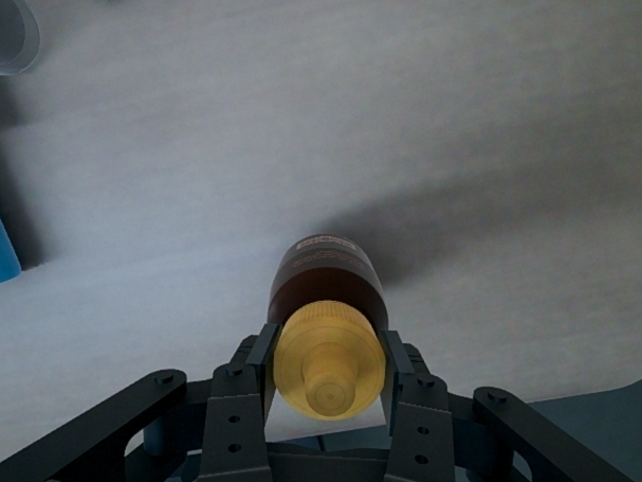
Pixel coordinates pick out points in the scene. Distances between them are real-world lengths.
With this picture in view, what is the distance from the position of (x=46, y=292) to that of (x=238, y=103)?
0.623 feet

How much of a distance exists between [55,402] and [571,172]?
39.6 centimetres

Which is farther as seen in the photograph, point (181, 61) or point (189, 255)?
point (189, 255)

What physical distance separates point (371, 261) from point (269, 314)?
0.339ft

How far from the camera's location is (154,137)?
24.1 centimetres

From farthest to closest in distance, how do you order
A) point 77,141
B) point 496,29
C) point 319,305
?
point 77,141
point 496,29
point 319,305

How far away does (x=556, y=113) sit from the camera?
0.749 ft

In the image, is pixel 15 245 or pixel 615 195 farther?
pixel 15 245

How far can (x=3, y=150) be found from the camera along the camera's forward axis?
247 mm

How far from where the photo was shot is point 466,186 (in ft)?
0.788

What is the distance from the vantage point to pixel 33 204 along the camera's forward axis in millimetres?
254

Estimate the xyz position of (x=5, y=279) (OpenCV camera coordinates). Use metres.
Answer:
(-0.196, 0.024, 0.238)

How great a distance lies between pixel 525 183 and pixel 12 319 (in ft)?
1.192

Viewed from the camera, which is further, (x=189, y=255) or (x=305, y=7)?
(x=189, y=255)

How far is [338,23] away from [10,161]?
227mm

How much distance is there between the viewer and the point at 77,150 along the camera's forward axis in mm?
245

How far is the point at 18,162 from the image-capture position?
24.8cm

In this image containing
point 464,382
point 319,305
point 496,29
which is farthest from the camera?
point 464,382

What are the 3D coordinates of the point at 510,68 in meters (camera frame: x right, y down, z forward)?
(0.112, -0.102, 0.224)

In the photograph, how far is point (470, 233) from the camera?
247 millimetres

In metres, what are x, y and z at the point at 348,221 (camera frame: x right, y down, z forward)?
(0.018, -0.012, 0.248)

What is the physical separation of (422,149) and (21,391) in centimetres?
33.8

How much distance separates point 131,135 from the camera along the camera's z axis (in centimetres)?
24.1
